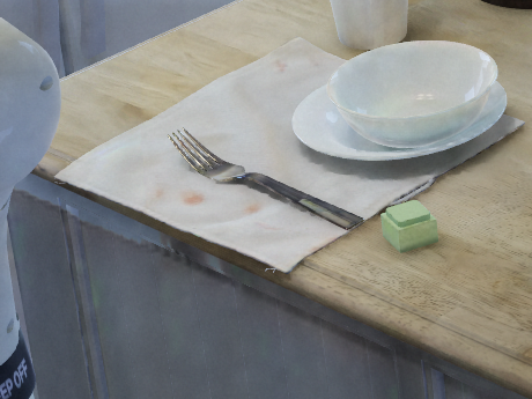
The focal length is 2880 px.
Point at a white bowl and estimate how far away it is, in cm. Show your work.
Location: (383, 98)
Edge pixels: (337, 109), (497, 77)
Size in pixels = sqrt((497 - 337)**2 + (109 - 77)**2) = 163 px
Real size ~ 13.0 cm
Depth = focal length * real size / size in pixels = 2880 * 13.0 / 163 = 229.7 cm
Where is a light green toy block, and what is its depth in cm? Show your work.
Location: (408, 226)
Edge pixels: (402, 203), (415, 248)
Size in pixels = sqrt((415 - 402)**2 + (248 - 203)**2) = 47 px
Real size ~ 3.6 cm
Depth = focal length * real size / size in pixels = 2880 * 3.6 / 47 = 220.6 cm
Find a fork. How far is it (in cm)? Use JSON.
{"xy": [295, 194], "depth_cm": 221.4}
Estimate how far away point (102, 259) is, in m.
2.39
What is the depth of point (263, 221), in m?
2.19
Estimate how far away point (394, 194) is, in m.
2.21
